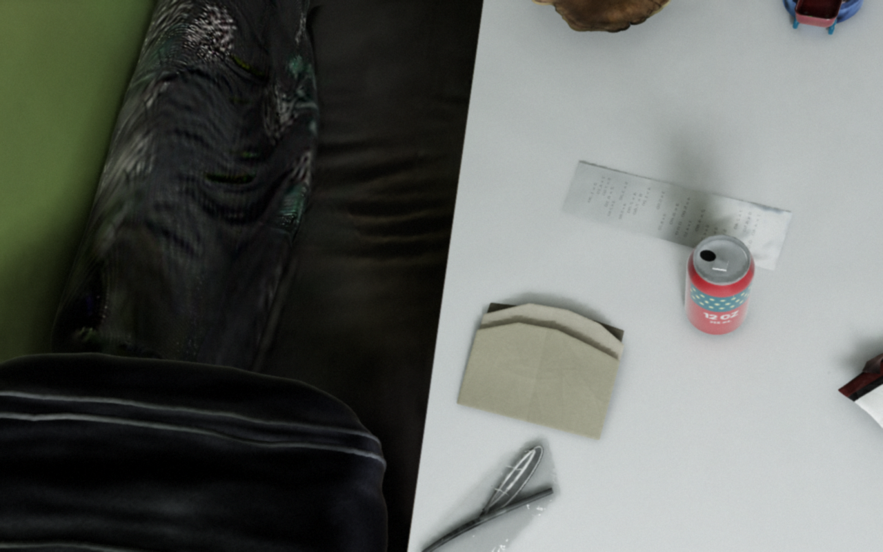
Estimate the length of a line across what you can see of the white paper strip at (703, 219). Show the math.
True size ≈ 25.2 cm
Endpoints: (572, 182), (783, 242)
Size in the image = √((783 - 572)² + (242 - 182)²) = 219 px
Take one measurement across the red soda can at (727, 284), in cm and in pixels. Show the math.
True size ≈ 6.4 cm
Endpoints: (685, 282), (751, 286)
Size in the image = √((751 - 685)² + (286 - 282)²) = 66 px
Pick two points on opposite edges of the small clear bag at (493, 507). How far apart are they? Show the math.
True size ≈ 6.8 cm
Endpoints: (474, 488), (520, 534)
Size in the image = √((520 - 474)² + (534 - 488)²) = 65 px
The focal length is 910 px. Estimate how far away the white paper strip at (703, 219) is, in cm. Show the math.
Distance = focal length × true size / size in the image = 910 × 25.2 / 219 = 104.7 cm
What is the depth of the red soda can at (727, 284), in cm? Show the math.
Distance = focal length × true size / size in the image = 910 × 6.4 / 66 = 88.2 cm
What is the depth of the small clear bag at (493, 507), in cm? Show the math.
Distance = focal length × true size / size in the image = 910 × 6.8 / 65 = 95.2 cm
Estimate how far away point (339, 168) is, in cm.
147.4
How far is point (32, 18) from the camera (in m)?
1.242
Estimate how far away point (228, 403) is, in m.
1.038
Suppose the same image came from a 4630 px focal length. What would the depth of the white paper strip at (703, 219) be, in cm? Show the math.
Distance = focal length × true size / size in the image = 4630 × 25.2 / 219 = 532.8 cm
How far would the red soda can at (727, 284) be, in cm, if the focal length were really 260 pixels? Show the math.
Distance = focal length × true size / size in the image = 260 × 6.4 / 66 = 25.2 cm
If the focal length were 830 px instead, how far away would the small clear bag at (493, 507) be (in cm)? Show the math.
Distance = focal length × true size / size in the image = 830 × 6.8 / 65 = 86.8 cm
